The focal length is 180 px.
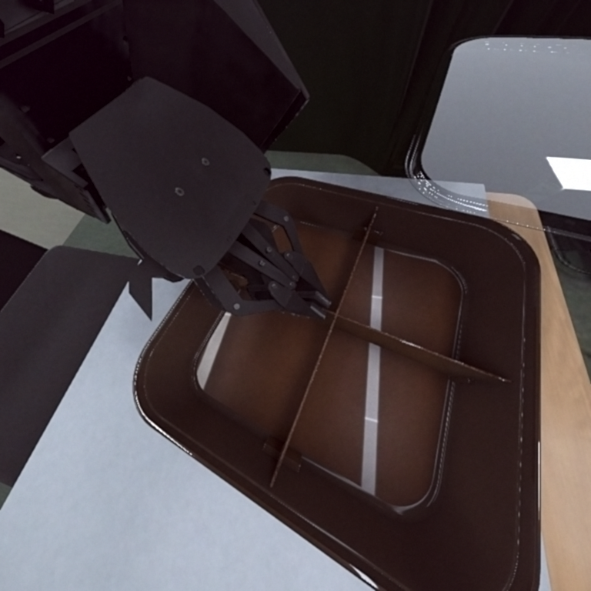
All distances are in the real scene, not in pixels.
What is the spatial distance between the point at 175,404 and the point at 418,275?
27.2 centimetres

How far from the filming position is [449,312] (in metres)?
0.185

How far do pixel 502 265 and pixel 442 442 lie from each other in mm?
162

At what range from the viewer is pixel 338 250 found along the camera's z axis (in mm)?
225

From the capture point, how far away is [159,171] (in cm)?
6.2

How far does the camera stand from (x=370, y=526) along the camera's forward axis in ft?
0.378

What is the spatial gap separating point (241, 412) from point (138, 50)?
0.226 meters

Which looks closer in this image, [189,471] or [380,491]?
[380,491]

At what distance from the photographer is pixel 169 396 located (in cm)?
14.8

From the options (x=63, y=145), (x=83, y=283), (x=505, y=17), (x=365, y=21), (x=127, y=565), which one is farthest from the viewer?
(x=365, y=21)

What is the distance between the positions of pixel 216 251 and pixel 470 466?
0.214m

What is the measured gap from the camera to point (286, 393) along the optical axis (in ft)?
0.565

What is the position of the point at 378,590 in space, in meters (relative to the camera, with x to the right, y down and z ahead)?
(0.040, 0.141, 0.084)

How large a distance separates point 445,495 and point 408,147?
49.56 inches

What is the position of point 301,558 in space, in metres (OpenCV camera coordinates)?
(0.005, 0.235, 0.158)

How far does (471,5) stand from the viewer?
536 mm

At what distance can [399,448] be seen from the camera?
0.149 meters

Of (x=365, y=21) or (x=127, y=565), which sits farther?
(x=365, y=21)

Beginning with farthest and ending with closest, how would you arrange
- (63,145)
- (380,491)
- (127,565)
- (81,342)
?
1. (81,342)
2. (127,565)
3. (380,491)
4. (63,145)

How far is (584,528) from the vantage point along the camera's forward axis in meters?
0.162

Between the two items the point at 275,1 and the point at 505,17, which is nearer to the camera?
the point at 505,17

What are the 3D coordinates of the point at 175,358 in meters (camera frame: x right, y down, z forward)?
(-0.113, 0.059, 0.166)

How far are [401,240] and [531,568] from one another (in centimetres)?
22.8
